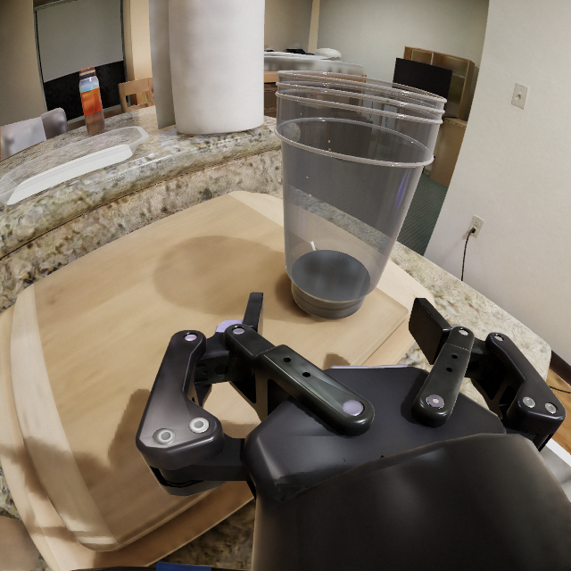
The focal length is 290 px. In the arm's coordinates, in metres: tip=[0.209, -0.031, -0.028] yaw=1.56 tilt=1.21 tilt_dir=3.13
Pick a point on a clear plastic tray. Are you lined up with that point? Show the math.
Clear plastic tray: pixel (39, 171)
Going straight down, the gripper lands at: (323, 352)
Offset right in the image: about -0.388 m
Offset up in the image: about 0.195 m
Image right, in the arm's axes = (cos(yaw), sin(yaw)) = (cos(1.56), sin(1.56)) = (0.011, 1.000)
Image up, in the arm's axes = (-sin(yaw), cos(yaw)) = (-1.000, 0.011)
Move = offset right * image right + offset up * image up = -0.388 * (0.011, 1.000) + 0.195 * (-1.000, 0.011) = (-0.199, -0.386) m
Target = tip + move = (0.209, -0.031) + (-0.199, -0.386) = (0.010, -0.417) m
Distance to move = sqrt((-0.199)^2 + (-0.386)^2) = 0.434 m
Lined up (within 0.02 m)? 0.434 >= 0.02, so no
